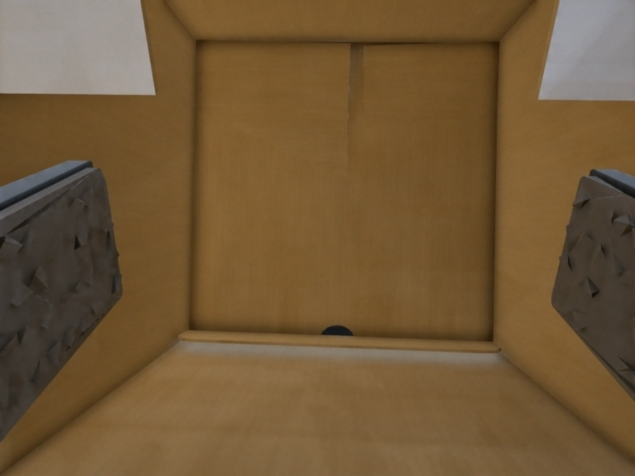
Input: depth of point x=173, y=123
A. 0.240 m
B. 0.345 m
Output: A
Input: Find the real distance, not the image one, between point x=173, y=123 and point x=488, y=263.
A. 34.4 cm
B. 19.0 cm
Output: B
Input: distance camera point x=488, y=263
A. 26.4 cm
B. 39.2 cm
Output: A
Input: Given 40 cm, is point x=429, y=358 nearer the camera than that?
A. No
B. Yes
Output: B
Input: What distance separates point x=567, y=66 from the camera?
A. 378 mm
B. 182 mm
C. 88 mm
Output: C
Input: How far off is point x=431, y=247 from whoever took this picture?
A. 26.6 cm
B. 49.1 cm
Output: A
